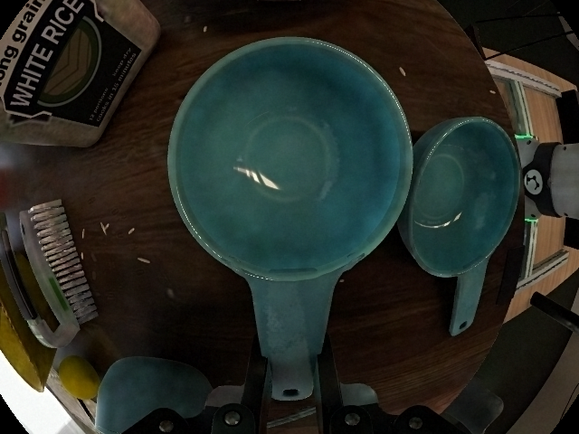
Of the pair the scrub brush @ (59, 297) and the blue measuring cup @ (294, 175), the one farther out is the scrub brush.
Of the pair the yellow toy lemon @ (87, 384) and the point at (320, 85), the one farther out is the yellow toy lemon @ (87, 384).
Of the pair the point at (417, 369) and the point at (109, 400), the one farther out is the point at (417, 369).
Of the pair the point at (334, 261) and the point at (365, 42), the one farther out is the point at (365, 42).
